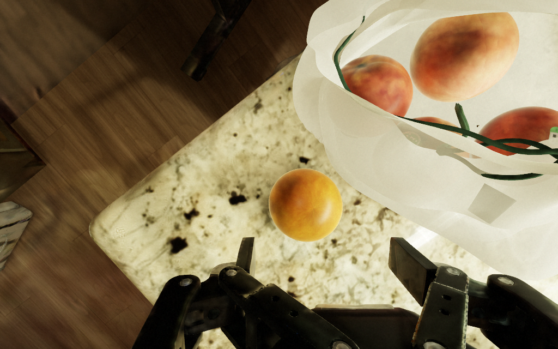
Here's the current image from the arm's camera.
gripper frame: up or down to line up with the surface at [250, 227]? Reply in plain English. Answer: Move the gripper down.
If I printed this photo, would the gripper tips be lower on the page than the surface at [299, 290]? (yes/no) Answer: No.
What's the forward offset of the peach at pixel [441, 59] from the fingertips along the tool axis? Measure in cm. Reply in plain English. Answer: About 2.6 cm.
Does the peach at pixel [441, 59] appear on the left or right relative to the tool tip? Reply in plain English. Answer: Right, judging by the image.
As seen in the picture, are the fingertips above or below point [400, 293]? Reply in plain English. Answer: In the picture, the fingertips are above point [400, 293].
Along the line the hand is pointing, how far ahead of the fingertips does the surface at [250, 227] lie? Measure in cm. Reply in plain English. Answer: The surface at [250, 227] is 7.5 cm ahead.
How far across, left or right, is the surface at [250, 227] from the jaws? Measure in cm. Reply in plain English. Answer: Close to 5.5 cm left.
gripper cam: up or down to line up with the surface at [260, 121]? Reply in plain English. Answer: That's a move up.
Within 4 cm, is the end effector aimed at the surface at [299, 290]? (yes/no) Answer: No.
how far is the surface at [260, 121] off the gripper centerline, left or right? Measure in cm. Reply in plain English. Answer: 4.4 cm left or so.
